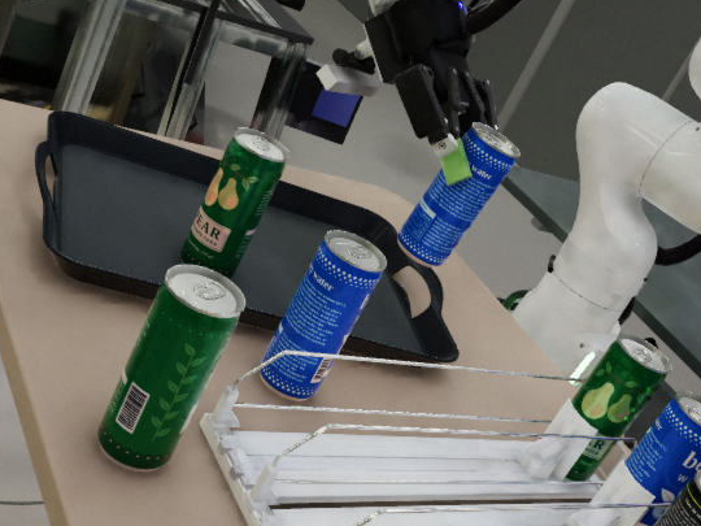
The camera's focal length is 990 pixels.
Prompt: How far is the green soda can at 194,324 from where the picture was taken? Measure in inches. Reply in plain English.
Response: Roughly 23.1 inches.

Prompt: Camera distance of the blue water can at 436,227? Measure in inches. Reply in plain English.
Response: 35.7 inches.

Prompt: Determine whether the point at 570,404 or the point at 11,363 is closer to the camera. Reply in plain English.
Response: the point at 11,363

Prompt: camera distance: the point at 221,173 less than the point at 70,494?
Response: no

